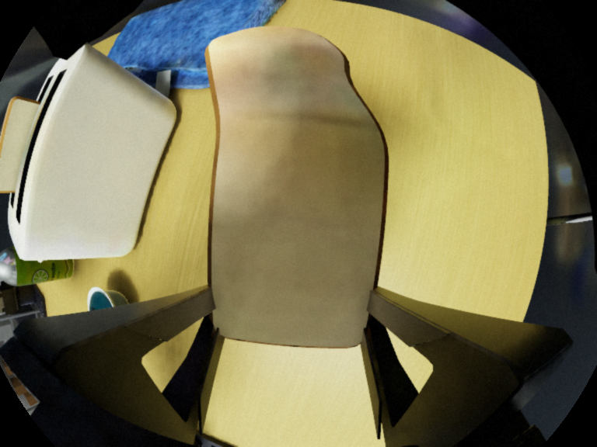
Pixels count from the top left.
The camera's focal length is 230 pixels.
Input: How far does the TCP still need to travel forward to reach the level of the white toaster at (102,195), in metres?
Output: 0.095 metres.
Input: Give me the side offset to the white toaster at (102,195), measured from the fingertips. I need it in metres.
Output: Left: 0.202 metres.
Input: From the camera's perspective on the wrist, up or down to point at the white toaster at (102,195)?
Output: Up.
